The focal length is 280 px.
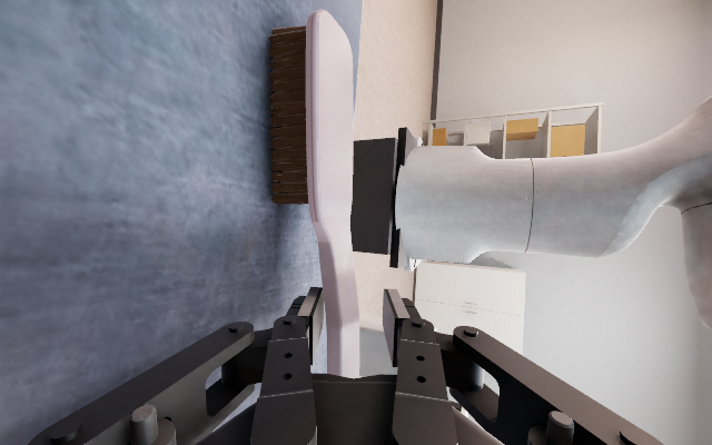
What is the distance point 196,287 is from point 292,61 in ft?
0.364

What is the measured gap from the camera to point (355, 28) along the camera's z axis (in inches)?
8.96

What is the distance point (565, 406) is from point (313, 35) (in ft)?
0.518

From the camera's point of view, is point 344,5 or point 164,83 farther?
point 344,5

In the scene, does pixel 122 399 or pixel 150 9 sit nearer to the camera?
pixel 122 399

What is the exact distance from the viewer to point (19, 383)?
71mm

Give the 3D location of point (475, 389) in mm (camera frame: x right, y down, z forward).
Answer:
(43, 60, 102)

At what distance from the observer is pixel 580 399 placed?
0.073 m

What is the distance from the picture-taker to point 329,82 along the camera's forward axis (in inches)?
5.36

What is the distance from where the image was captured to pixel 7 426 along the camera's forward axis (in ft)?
0.227

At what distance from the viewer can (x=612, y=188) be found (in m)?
0.263

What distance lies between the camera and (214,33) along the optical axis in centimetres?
11.5

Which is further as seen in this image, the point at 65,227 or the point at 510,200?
the point at 510,200

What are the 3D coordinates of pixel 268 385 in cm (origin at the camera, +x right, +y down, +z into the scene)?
(-2.1, 3.9, 6.8)

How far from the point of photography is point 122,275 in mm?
90

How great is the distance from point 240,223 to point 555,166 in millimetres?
311

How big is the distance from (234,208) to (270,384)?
0.082m
